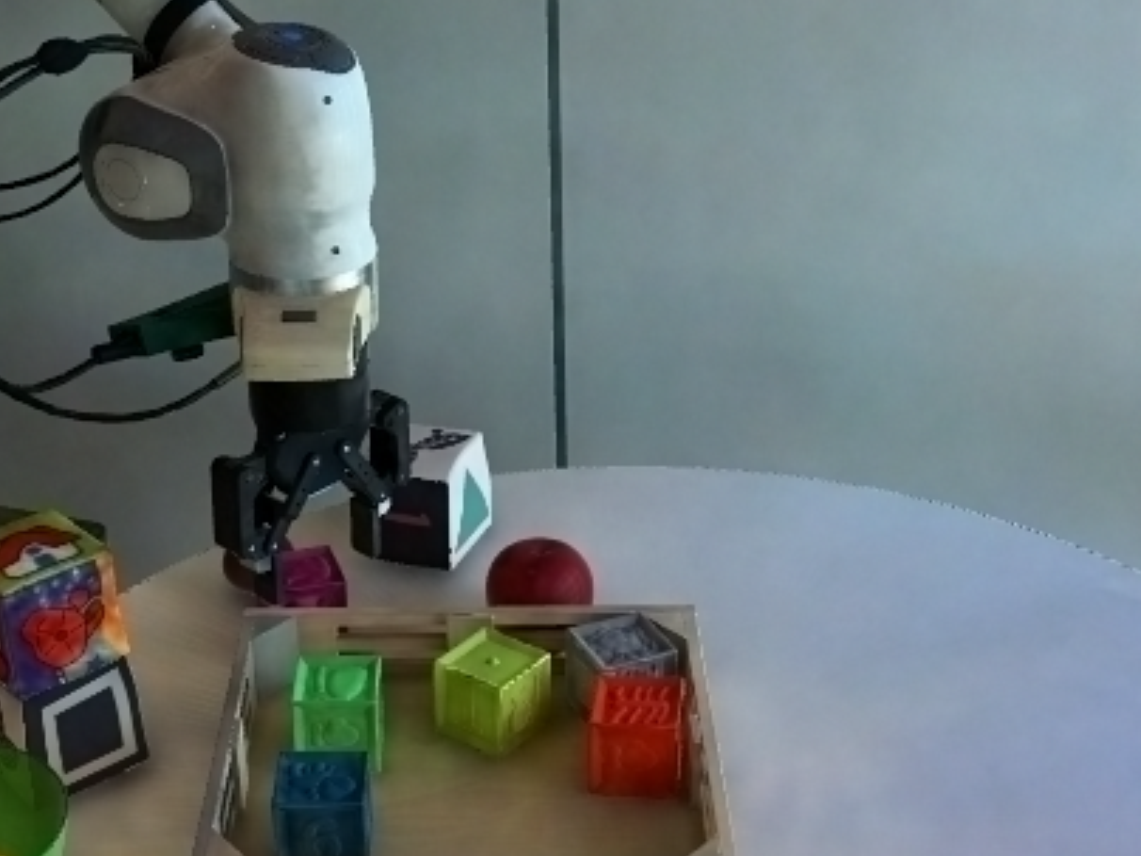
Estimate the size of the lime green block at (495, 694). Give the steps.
Actual span ≈ 8.5 cm
Endpoints: (435, 669), (550, 717)
Span in pixels = √((550 - 435)² + (717 - 669)²) = 125 px
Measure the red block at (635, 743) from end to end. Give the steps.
Actual span ≈ 7.3 cm
Endpoints: (635, 675), (635, 795)
Span in pixels = 795 - 675 = 120 px
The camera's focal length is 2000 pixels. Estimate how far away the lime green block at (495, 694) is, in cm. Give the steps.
Depth = focal length × actual span / span in pixels = 2000 × 8.5 / 125 = 136.0 cm
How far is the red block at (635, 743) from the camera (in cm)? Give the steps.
Depth = focal length × actual span / span in pixels = 2000 × 7.3 / 120 = 121.7 cm
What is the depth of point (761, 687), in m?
1.33
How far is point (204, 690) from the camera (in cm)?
136.6
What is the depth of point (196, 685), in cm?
137.3
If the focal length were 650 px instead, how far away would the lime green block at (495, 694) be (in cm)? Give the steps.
Depth = focal length × actual span / span in pixels = 650 × 8.5 / 125 = 44.2 cm
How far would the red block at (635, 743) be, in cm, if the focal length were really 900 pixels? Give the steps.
Depth = focal length × actual span / span in pixels = 900 × 7.3 / 120 = 54.8 cm
